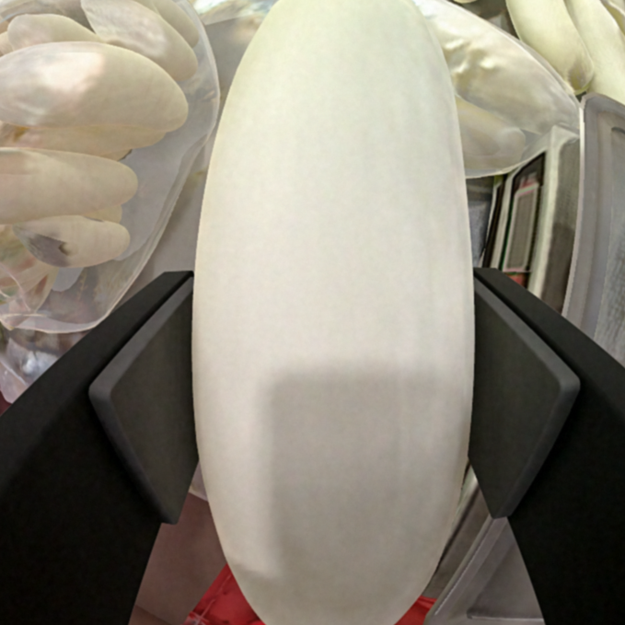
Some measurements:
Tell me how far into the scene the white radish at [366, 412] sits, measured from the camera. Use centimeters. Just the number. 3.2
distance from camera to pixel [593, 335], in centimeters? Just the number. 12.1
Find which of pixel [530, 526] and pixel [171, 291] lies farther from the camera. pixel [171, 291]
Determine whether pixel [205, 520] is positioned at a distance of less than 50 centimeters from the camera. No
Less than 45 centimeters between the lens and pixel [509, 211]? Yes
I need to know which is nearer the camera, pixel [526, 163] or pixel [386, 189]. pixel [386, 189]
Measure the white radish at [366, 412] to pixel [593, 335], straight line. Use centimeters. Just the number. 15.3
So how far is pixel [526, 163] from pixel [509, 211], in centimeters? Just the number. 3.8
